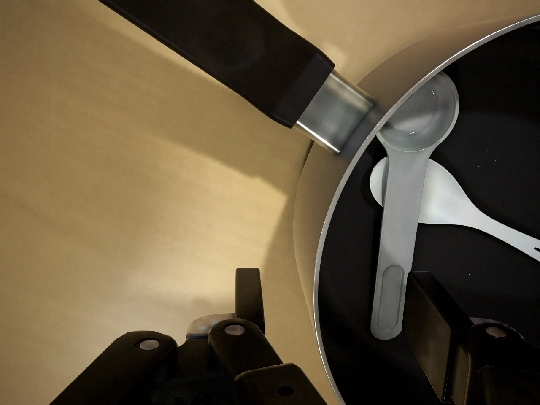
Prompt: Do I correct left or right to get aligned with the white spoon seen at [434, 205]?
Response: right

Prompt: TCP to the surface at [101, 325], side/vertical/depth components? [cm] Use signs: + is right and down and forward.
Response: [-10.7, +7.0, +11.4]

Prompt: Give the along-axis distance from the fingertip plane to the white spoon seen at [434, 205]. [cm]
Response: 10.8

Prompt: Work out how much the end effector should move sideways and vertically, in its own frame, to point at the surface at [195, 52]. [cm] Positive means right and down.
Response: [-4.3, -7.5]

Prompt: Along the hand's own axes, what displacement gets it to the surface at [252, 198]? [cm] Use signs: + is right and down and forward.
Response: [-2.3, -0.2, +11.4]

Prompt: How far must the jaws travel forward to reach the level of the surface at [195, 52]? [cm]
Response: 3.3

